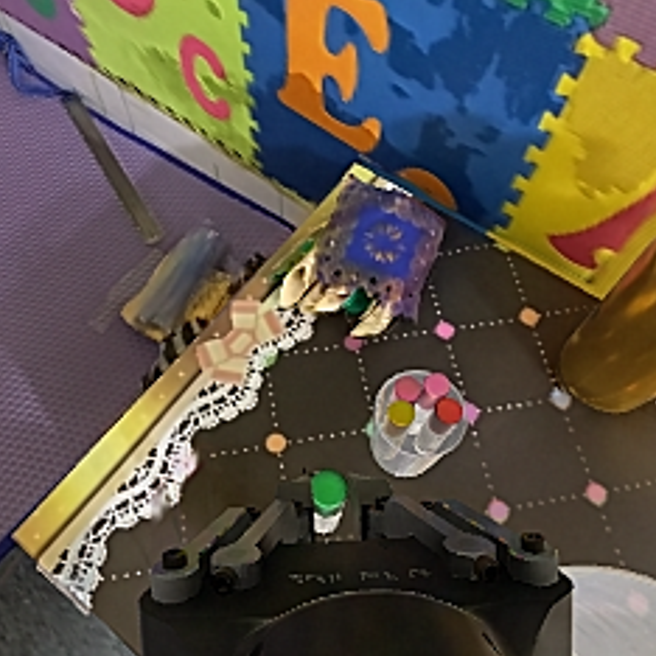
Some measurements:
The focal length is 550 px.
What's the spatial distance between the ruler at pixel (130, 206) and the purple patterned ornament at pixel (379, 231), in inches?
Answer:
19.7 in.
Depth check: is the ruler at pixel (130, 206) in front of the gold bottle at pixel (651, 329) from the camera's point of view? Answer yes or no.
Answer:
No.
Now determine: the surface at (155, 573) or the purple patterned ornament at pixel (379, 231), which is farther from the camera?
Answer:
The purple patterned ornament at pixel (379, 231).
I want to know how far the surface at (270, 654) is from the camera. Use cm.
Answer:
8.1 cm.
